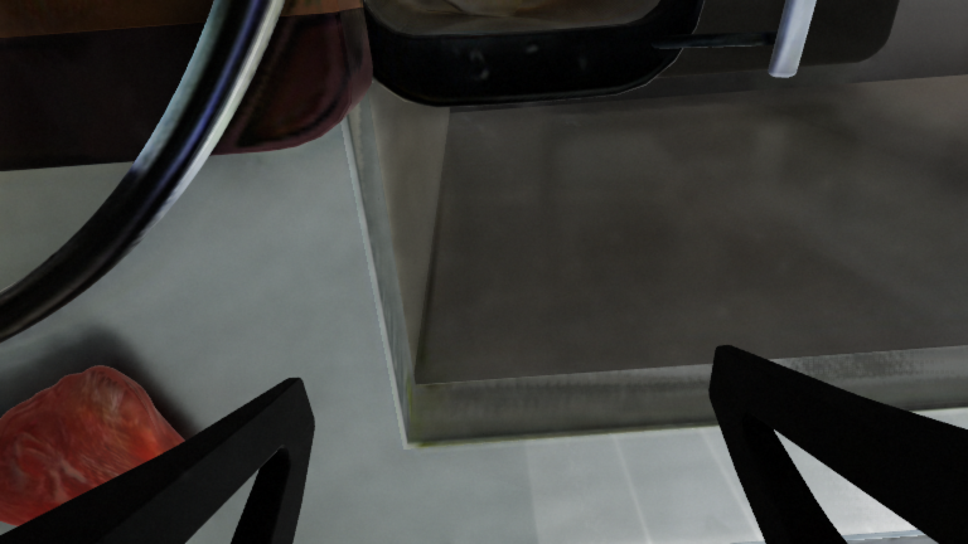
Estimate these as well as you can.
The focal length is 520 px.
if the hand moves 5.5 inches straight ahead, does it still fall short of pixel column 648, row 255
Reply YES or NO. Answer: YES.
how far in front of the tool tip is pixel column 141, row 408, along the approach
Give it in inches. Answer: Approx. 1.3 inches.
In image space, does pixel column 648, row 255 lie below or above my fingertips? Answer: Above.
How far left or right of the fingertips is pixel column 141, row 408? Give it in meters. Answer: Left: 0.109 meters.
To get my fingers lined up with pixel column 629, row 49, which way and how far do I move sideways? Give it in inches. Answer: Right: 2.3 inches.
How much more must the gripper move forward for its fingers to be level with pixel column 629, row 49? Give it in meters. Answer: Approx. 0.149 meters.
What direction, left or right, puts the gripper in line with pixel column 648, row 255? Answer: Right.
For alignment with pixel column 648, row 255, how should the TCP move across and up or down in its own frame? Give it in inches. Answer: Right: 4.5 inches, then down: 3.4 inches.
